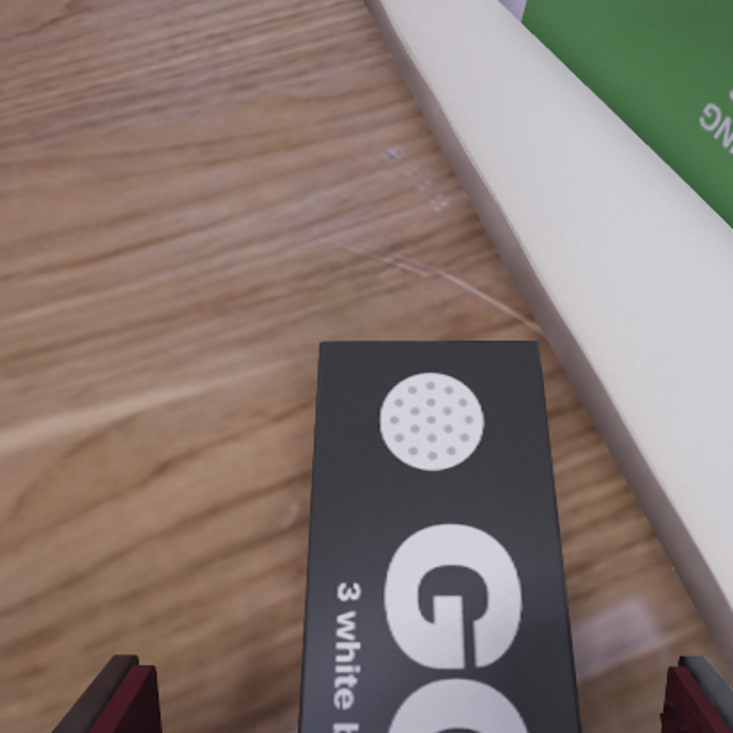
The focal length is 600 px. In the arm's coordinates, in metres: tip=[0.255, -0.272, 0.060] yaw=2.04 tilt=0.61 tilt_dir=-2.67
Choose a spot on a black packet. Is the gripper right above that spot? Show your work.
Black packet: at (489, 628)
Spot straight below the gripper: (405, 702)
Error right in the picture ~ 0.013 m
Error up in the picture ~ 0.014 m
Picture right, in the arm's axes = (cos(yaw), sin(yaw)) = (cos(2.04), sin(2.04)) = (-0.452, 0.892)
Picture up, in the arm's axes = (-sin(yaw), cos(yaw)) = (-0.892, -0.452)
Move = error right * picture right + error up * picture up = 0.013 * (-0.452, 0.892) + 0.014 * (-0.892, -0.452) = (-0.018, 0.005) m
Goal = tip + move = (0.255, -0.272) + (-0.018, 0.005) = (0.237, -0.267) m
Distance to move = sqrt((-0.018)**2 + 0.005**2) = 0.019 m
Lined up (within 0.02 m)? 0.019 < 0.02, so yes
